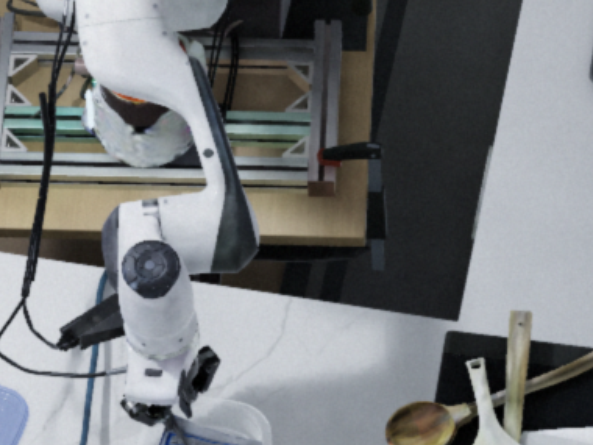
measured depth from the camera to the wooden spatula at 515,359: 3.6 m
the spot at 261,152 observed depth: 4.4 m
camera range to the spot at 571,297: 4.0 m
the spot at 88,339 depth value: 3.7 m
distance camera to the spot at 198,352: 3.8 m
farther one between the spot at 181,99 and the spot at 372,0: the spot at 372,0
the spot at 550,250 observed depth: 4.1 m
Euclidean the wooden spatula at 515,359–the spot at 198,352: 0.5 m
